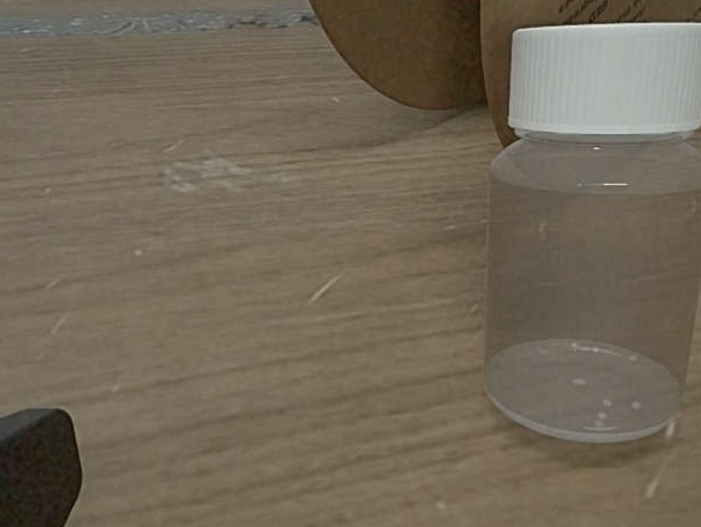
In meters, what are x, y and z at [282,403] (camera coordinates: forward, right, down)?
(0.150, -0.016, 0.034)

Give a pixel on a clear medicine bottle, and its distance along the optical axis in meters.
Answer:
(562, 253), 0.110 meters

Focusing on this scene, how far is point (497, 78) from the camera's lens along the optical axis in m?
0.135

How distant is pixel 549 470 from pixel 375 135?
0.142m

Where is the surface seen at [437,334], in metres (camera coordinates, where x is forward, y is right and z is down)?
(0.165, 0.024, 0.019)

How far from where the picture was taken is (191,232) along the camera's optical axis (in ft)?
0.639

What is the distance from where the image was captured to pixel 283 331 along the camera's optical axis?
0.166 m

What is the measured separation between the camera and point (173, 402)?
15.0 centimetres

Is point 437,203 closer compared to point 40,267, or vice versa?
point 40,267

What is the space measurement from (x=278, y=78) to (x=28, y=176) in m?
0.103

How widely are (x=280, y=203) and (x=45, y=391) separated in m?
0.087

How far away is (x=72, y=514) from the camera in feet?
0.429

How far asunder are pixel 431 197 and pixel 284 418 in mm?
96

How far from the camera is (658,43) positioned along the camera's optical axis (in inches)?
3.93

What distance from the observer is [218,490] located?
13.4cm

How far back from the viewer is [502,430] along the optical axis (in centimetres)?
14.3
